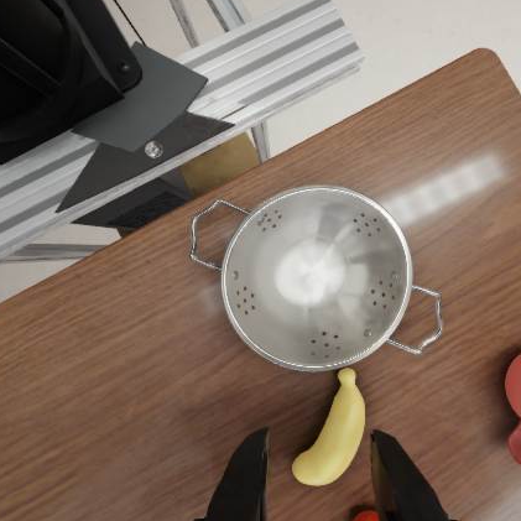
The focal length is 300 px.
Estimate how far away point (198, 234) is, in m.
0.194
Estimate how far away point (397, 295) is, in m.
0.170
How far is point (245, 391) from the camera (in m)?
0.190
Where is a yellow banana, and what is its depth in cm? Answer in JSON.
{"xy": [340, 428], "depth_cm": 17.3}
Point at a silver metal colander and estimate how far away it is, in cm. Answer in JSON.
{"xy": [293, 291], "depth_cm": 19.1}
